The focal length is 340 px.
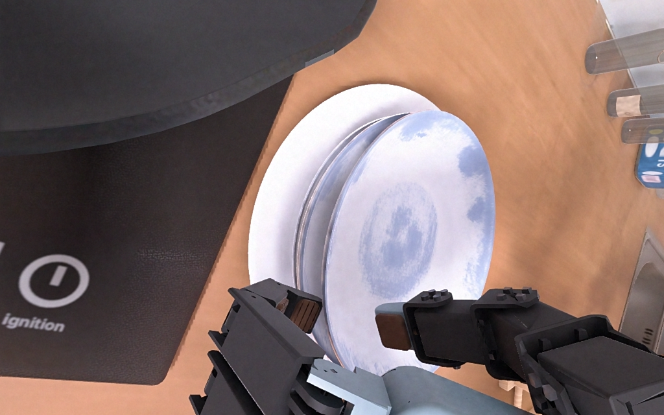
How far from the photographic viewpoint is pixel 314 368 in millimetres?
94

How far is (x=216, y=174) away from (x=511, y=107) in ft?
1.20

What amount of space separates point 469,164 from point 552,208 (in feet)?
1.00

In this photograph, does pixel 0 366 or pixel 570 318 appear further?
pixel 0 366

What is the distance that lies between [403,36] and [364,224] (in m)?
0.18

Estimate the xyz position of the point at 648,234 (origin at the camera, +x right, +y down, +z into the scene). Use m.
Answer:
(0.739, 0.063, 0.785)

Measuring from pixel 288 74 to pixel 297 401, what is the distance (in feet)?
0.32

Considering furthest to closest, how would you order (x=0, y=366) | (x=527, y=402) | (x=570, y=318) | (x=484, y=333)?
1. (x=527, y=402)
2. (x=0, y=366)
3. (x=484, y=333)
4. (x=570, y=318)

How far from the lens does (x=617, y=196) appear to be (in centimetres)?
65.2

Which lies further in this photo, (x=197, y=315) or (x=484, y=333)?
(x=197, y=315)

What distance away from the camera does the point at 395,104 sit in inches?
11.17

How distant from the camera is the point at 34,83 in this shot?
0.329 ft

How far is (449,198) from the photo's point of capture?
302 mm

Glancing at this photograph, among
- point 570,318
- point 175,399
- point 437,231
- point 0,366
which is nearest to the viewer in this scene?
point 570,318

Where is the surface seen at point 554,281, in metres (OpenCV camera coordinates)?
(0.357, 0.118, 0.539)

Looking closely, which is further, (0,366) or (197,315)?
(197,315)

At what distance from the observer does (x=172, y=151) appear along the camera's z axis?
20.2 cm

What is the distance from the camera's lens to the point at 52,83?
0.336 ft

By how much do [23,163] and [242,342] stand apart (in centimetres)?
14.7

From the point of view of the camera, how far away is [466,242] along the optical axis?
0.32 metres

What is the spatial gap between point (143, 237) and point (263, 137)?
0.323ft

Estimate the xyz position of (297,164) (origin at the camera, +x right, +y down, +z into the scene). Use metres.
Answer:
(-0.025, -0.031, 0.241)

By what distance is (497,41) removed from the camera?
380 millimetres
